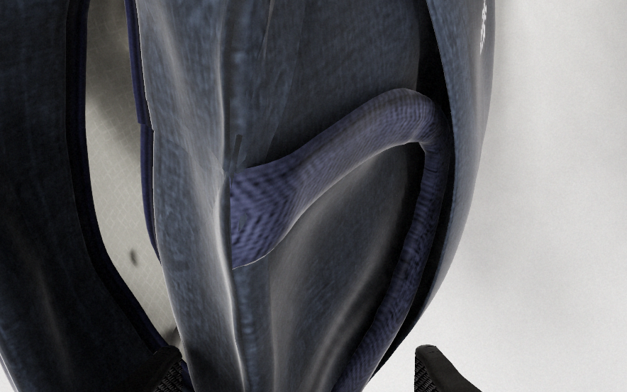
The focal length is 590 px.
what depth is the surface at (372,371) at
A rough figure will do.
19 centimeters

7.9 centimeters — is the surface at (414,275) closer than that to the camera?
no

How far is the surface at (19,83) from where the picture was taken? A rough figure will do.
13 centimeters

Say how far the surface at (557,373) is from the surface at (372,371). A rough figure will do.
27 centimeters

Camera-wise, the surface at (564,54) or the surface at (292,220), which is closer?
the surface at (292,220)

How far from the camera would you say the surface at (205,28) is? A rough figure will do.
9 centimeters

